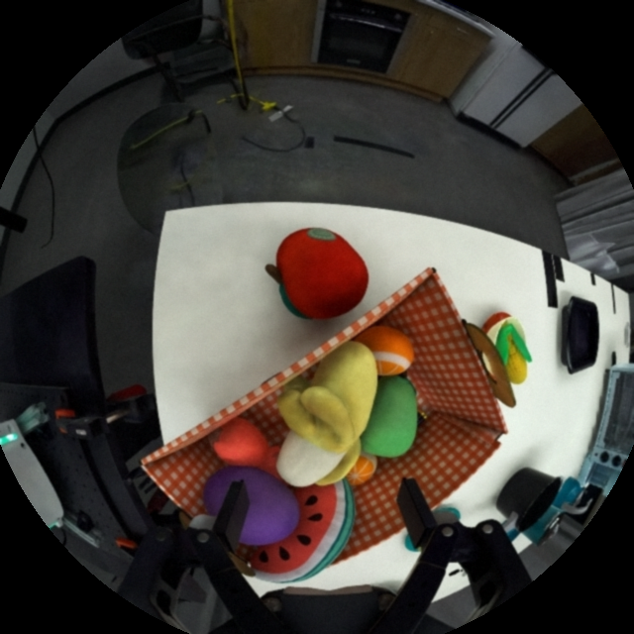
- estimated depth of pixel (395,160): 108.7 centimeters.
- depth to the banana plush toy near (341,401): 13.7 centimeters.
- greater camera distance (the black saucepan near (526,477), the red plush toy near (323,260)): The black saucepan.
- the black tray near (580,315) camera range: 29.3 centimeters.
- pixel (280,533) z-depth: 12.0 centimeters.
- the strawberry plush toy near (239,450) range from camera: 16.0 centimeters.
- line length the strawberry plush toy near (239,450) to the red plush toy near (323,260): 15.9 centimeters.
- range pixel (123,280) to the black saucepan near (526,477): 159.9 centimeters.
